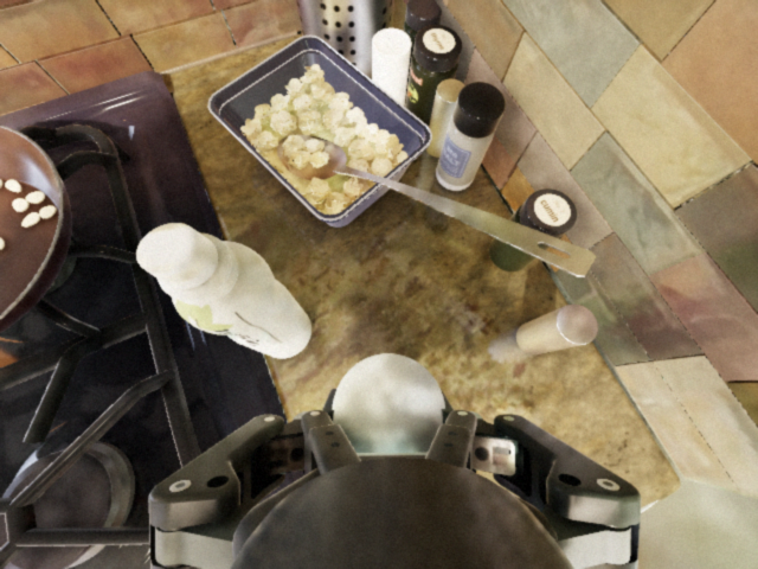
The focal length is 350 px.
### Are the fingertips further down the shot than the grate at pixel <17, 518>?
no

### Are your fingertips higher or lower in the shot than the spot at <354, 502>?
higher

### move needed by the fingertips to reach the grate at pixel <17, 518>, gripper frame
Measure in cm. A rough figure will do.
left: 25; down: 9; forward: 3

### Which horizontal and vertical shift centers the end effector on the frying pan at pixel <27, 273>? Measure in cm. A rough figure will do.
left: 29; up: 8

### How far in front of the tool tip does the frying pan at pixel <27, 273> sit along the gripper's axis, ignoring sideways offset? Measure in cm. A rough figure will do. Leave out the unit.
8

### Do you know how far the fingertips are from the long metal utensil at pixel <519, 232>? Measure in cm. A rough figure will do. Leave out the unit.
15

